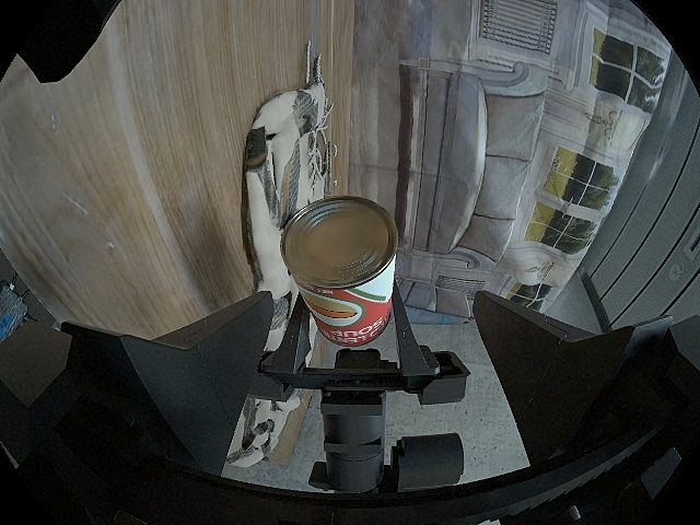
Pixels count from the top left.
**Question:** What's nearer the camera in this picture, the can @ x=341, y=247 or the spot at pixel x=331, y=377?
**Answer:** The can @ x=341, y=247 is nearer the lens.

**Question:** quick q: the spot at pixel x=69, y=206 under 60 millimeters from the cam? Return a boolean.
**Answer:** false

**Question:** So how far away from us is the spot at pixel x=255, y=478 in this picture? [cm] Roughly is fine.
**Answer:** About 66 centimeters.

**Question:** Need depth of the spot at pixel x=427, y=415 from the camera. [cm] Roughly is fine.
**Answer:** Somewhere near 87 centimeters.

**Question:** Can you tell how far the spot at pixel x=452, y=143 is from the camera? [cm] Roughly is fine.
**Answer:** It's about 61 centimeters away.

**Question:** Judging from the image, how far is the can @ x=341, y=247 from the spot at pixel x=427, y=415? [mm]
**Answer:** Around 961 millimeters.

